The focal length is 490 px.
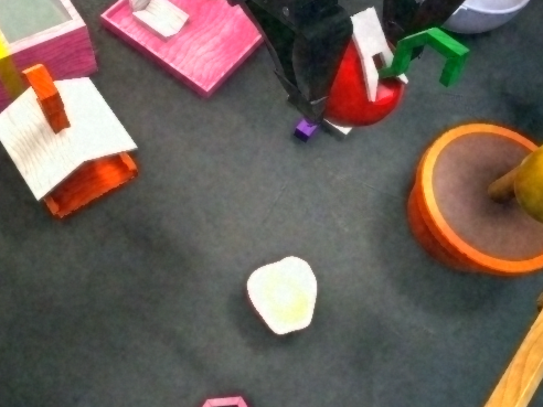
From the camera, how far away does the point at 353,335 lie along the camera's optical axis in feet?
1.256

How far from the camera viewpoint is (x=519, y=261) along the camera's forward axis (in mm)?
364

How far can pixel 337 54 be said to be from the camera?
0.608ft

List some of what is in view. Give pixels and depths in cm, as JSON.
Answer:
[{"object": "white forked block", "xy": [372, 35], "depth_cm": 22.2}, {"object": "small house-shaped box", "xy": [55, 156], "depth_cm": 33.0}, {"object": "halved apple", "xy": [295, 295], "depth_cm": 36.0}]

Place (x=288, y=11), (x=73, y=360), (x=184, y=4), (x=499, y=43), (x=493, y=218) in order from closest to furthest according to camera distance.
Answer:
(x=288, y=11), (x=73, y=360), (x=493, y=218), (x=184, y=4), (x=499, y=43)

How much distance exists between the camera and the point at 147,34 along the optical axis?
0.447 m

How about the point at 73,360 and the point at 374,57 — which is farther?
the point at 73,360

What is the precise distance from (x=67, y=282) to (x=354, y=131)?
276 millimetres

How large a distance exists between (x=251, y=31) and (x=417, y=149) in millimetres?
193

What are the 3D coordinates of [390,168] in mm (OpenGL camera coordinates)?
(107, 32, -444)

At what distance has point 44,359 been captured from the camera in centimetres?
34.0

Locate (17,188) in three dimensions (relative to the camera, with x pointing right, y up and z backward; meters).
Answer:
(-0.201, 0.012, -0.381)

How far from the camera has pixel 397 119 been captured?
18.30 inches

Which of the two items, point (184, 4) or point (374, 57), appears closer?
point (374, 57)

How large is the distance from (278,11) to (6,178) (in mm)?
303

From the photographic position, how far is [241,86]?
45.0 cm

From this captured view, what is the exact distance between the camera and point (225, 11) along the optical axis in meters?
0.472

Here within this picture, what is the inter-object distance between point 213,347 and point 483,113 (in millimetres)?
340
